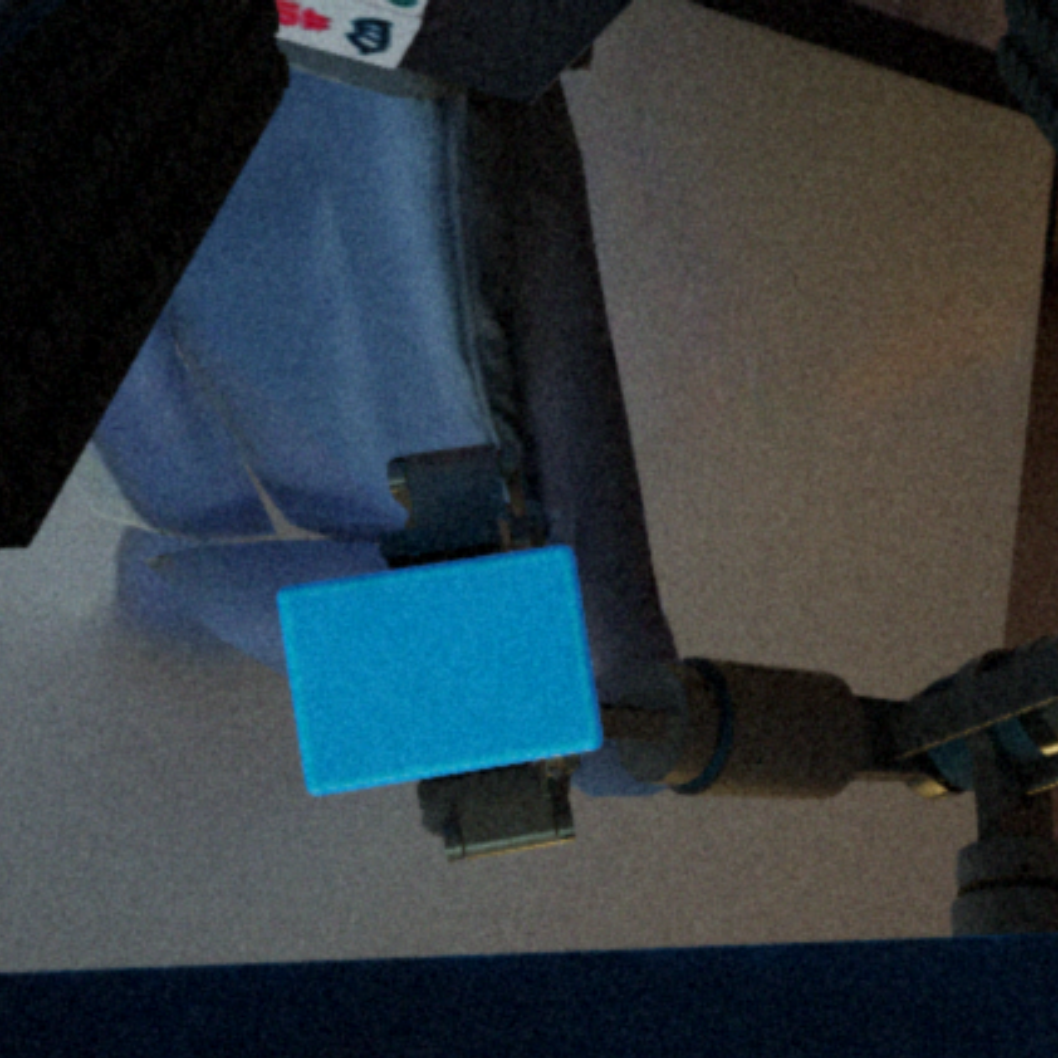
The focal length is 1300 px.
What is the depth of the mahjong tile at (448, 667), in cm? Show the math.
Actual size ≈ 5.0 cm
Opposite edges: (291, 692), (589, 646)
Size in the image = √((589 − 291)² + (692 − 646)²) = 302 px
Depth = focal length × actual size ÷ size in the image = 1300 × 5.0 ÷ 302 = 21.5 cm
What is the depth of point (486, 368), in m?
0.666
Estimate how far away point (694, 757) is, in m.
0.636
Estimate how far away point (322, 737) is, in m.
0.217
